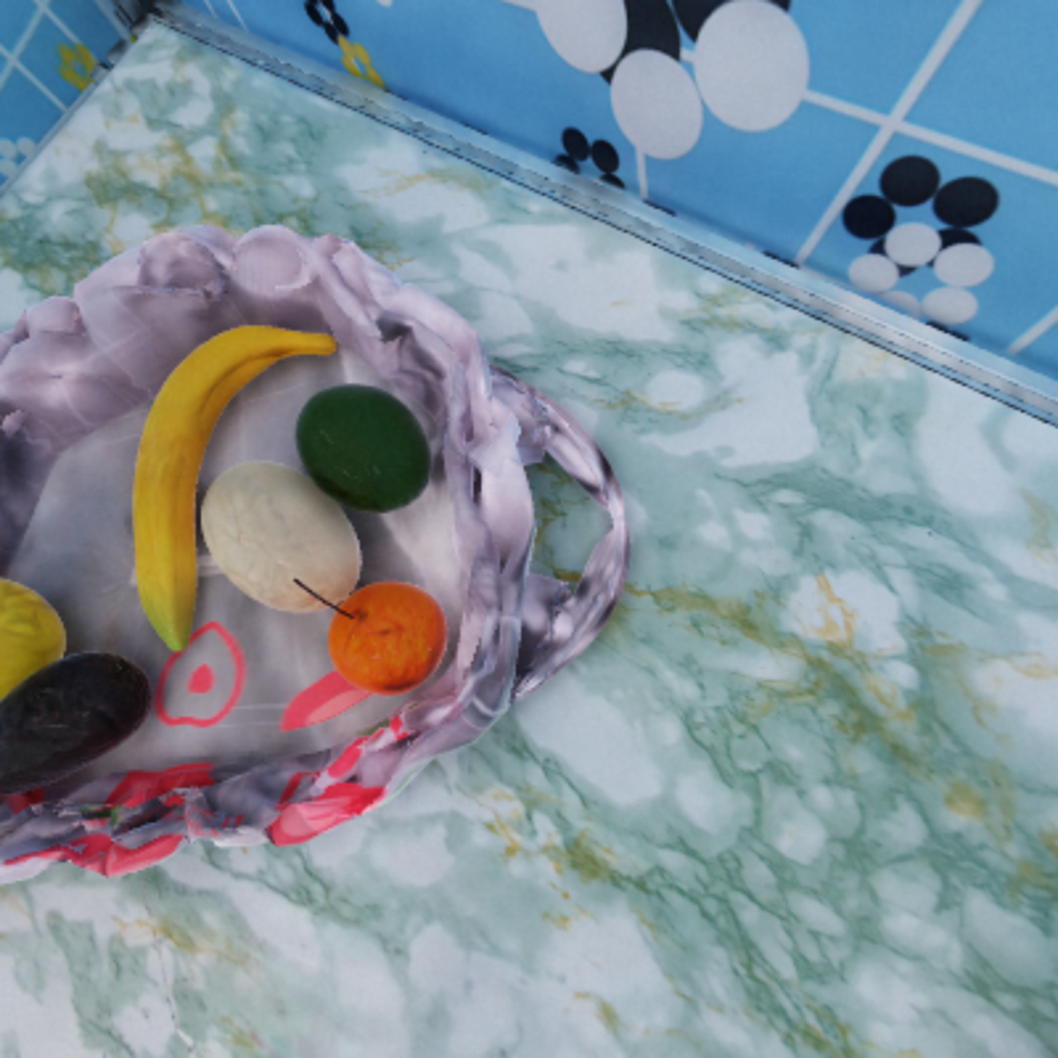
Tell me if the deep green fruit near (342, 445) would slide into a 11 cm opening without touching the sides. Answer: Yes
Estimate the real-world distance between the deep green fruit near (342, 445) and the yellow banana near (154, 490). (in centimeters) Reply in plain English. Answer: It comes to 12.6 cm.
Which is farther away in this picture, the yellow banana or the dark avocado? Reply in plain English. Answer: The yellow banana is further away.
